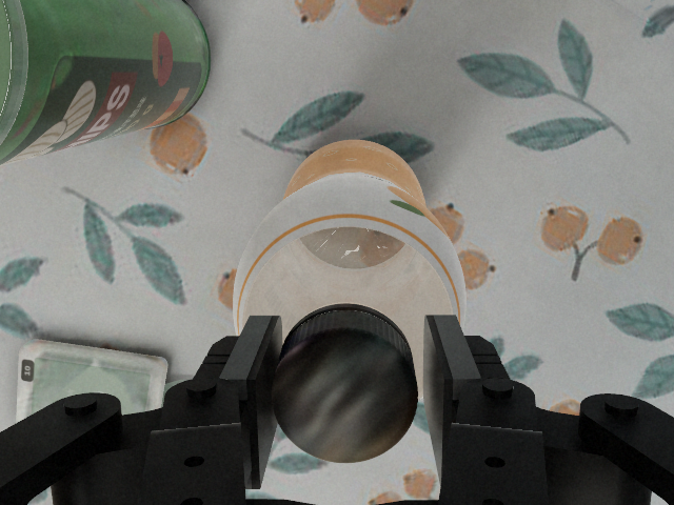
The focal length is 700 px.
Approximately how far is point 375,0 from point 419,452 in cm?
23.3

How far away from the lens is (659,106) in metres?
0.33

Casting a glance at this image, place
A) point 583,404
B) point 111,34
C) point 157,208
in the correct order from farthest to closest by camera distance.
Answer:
1. point 157,208
2. point 111,34
3. point 583,404

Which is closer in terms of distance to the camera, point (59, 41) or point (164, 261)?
point (59, 41)

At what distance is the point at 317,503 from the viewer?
390mm

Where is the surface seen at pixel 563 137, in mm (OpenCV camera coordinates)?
(108, -55, 335)

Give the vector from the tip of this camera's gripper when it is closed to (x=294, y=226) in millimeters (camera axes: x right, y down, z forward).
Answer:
(-14, -32, 21)

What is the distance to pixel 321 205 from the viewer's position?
0.18m

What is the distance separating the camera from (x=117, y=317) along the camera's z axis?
0.37 meters

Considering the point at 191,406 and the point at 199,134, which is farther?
the point at 199,134

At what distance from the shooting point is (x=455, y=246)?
35.1cm

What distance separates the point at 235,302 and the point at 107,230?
193 millimetres

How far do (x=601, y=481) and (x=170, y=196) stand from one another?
28.0cm

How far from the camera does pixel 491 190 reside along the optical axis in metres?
0.34

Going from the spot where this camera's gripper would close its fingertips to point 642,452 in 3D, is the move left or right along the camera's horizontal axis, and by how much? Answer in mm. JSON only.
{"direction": "right", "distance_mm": 39}

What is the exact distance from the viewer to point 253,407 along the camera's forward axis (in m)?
0.13

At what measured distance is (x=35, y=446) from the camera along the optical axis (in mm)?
101

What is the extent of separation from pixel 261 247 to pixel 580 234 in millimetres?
217

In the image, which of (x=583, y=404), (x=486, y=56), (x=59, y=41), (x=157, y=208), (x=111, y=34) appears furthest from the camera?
(x=157, y=208)

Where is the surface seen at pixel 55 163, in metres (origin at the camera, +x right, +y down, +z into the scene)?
(-0.139, -0.044, 0.348)

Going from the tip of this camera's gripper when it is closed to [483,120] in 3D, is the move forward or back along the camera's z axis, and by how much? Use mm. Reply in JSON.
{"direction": "forward", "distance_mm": 178}

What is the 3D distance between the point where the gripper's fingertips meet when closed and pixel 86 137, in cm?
12.3

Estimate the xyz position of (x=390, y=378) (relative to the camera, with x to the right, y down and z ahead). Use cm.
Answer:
(1.1, 2.5, 13.9)

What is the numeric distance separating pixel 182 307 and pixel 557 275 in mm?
192

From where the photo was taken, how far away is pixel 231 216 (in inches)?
13.83

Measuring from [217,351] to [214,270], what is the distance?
215 millimetres

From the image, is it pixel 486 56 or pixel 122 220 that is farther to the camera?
pixel 122 220
